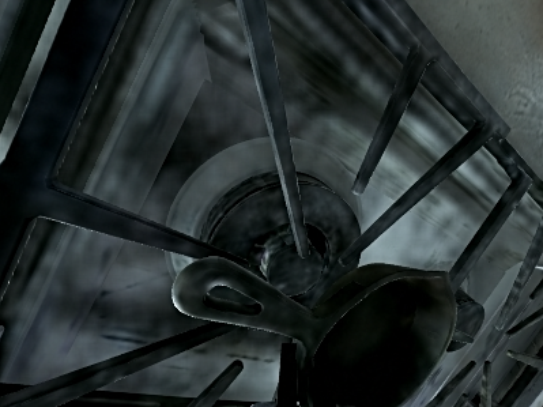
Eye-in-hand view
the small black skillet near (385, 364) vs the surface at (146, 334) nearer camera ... The small black skillet near (385, 364).
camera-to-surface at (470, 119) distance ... 16.1 cm.
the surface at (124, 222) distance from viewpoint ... 11.7 cm.
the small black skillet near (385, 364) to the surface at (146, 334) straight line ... 17.6 cm.
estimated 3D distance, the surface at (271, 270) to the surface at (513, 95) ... 24.1 cm.
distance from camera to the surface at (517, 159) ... 18.1 cm.
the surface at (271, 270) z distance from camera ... 17.2 cm.
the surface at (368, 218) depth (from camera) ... 24.0 cm.
